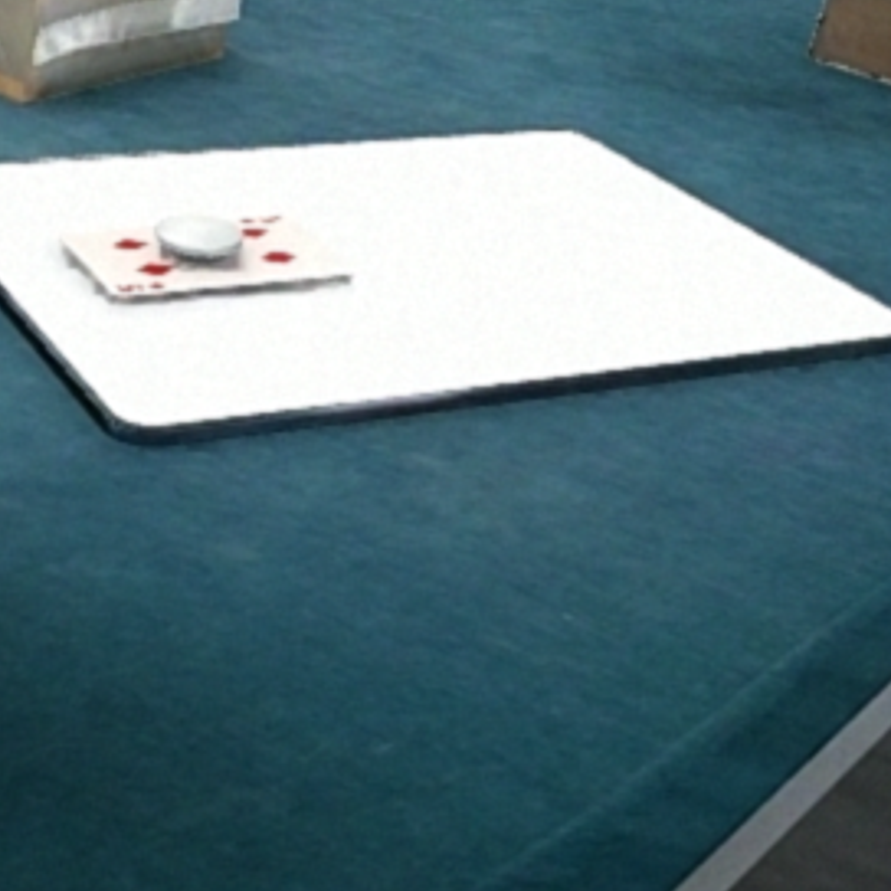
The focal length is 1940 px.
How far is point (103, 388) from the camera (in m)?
0.55
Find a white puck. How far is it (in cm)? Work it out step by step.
Location: (191, 230)
Edges: (158, 239), (242, 239)
Apparent size = 242 - 158 = 84 px
True size ≈ 2.7 cm
Distance = focal length · true size / apparent size = 1940 · 2.7 / 84 = 62.4 cm
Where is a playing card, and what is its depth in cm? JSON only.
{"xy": [126, 257], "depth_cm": 63.1}
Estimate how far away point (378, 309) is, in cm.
62.3
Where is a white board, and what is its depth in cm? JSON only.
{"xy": [555, 247], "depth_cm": 69.1}
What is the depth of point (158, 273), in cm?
62.2
